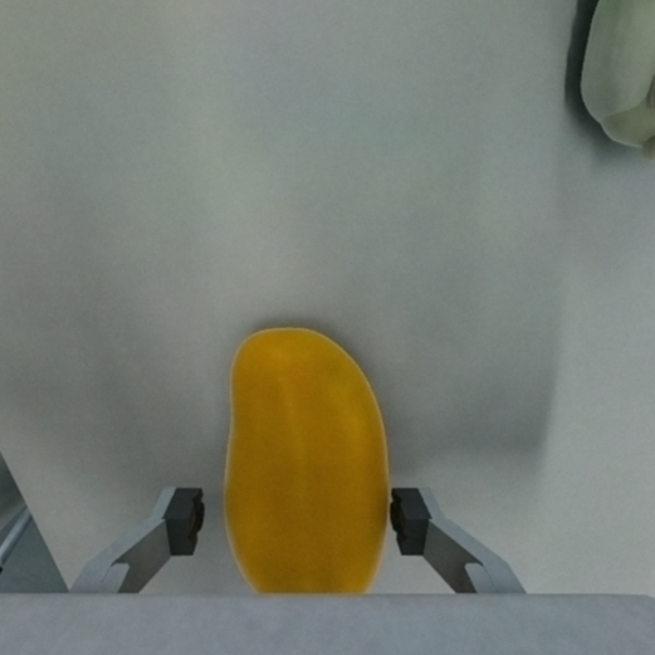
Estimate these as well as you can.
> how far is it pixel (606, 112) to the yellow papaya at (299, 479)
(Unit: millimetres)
141
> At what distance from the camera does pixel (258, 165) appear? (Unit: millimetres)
112
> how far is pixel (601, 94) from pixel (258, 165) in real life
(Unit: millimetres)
102
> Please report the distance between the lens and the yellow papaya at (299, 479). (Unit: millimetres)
103
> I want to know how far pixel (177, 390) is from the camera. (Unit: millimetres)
132
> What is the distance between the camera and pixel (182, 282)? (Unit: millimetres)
120
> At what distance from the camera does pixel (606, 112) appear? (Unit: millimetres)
103
